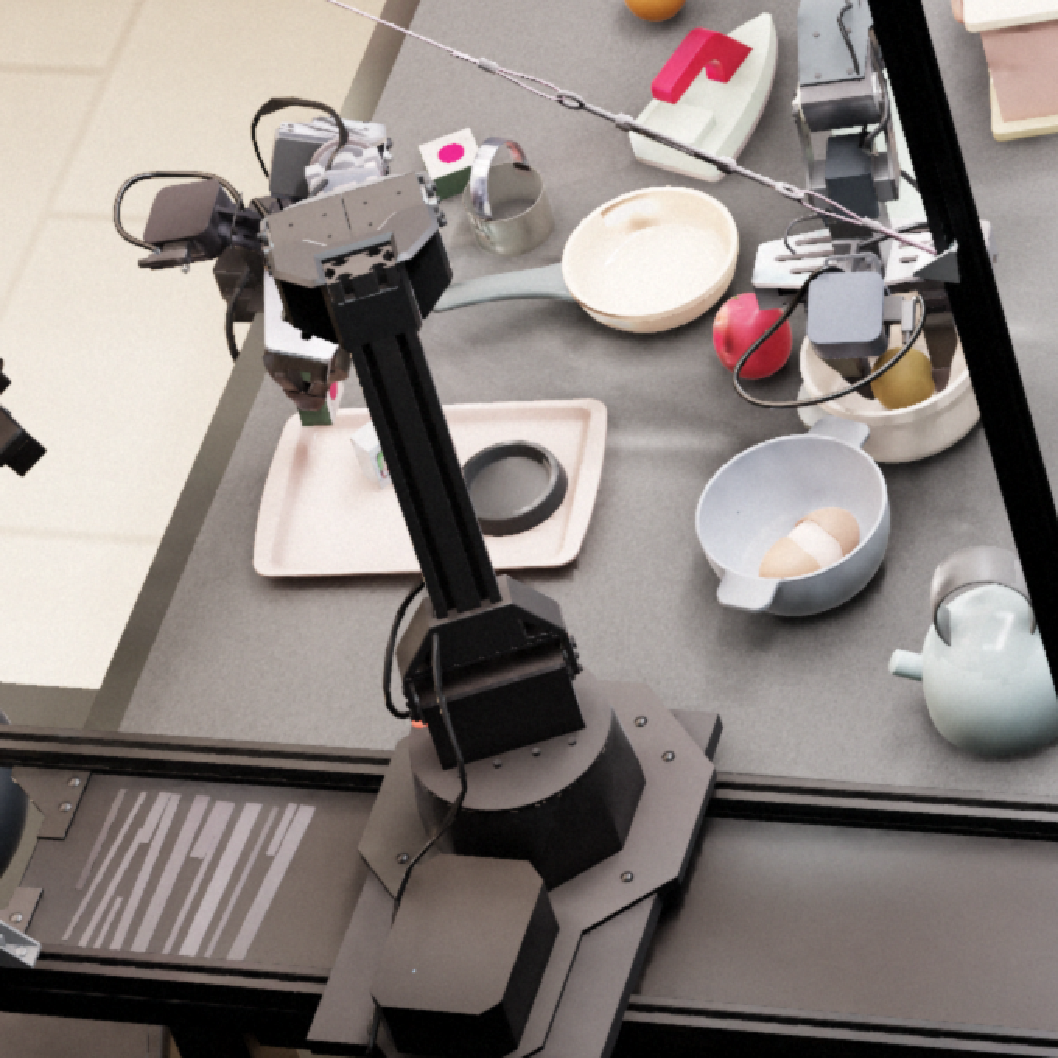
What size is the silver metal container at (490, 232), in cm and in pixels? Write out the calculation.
Actual size ≈ 8.1 cm
Edges: (485, 141), (524, 253)
Size in the image = √((524 − 485)² + (253 − 141)²) = 119 px
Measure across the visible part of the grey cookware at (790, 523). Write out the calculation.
Actual size ≈ 11.8 cm
Edges: (704, 552), (886, 493)
Size in the image = √((886 − 704)² + (552 − 493)²) = 191 px
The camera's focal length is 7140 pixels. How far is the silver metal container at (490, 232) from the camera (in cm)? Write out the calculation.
Distance from the camera = focal length × actual size ÷ size in the image = 7140 × 8.1 ÷ 119 = 486.0 cm
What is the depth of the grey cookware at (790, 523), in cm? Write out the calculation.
Distance from the camera = focal length × actual size ÷ size in the image = 7140 × 11.8 ÷ 191 = 441.1 cm
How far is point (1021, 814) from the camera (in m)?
4.243
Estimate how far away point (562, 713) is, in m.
4.217
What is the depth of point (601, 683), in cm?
425.3
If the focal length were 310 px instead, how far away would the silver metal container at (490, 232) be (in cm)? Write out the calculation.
Distance from the camera = focal length × actual size ÷ size in the image = 310 × 8.1 ÷ 119 = 21.1 cm
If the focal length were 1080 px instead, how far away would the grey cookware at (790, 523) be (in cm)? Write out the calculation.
Distance from the camera = focal length × actual size ÷ size in the image = 1080 × 11.8 ÷ 191 = 66.7 cm
